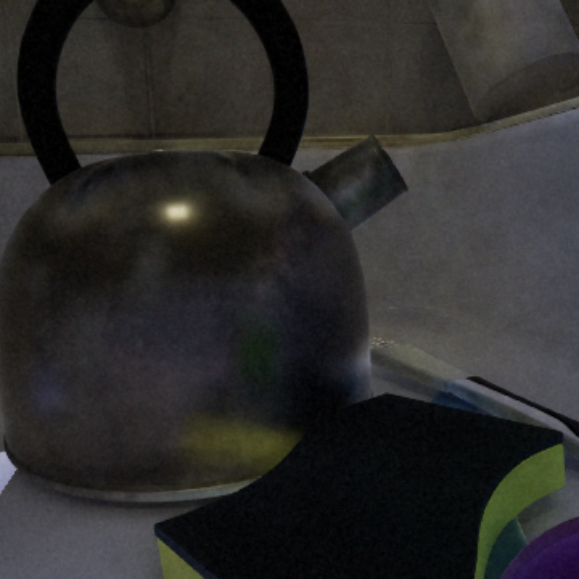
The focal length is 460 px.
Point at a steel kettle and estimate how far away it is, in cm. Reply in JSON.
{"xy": [193, 279], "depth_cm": 15.8}
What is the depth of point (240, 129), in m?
0.413
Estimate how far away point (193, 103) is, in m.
0.404
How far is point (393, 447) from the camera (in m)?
0.152
